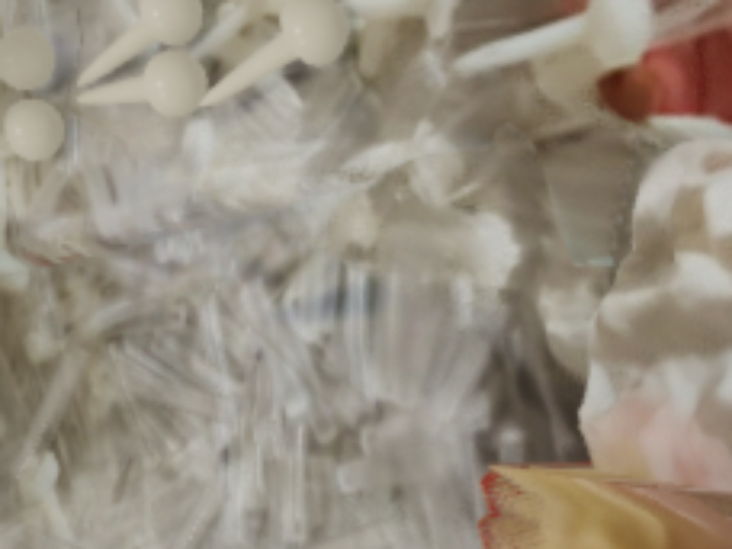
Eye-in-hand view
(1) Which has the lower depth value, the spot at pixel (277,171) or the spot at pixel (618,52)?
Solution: The spot at pixel (618,52).
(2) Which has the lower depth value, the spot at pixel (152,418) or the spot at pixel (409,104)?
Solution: The spot at pixel (409,104).
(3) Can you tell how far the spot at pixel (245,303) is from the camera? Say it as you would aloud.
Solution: Three hundred seventy-seven millimetres.
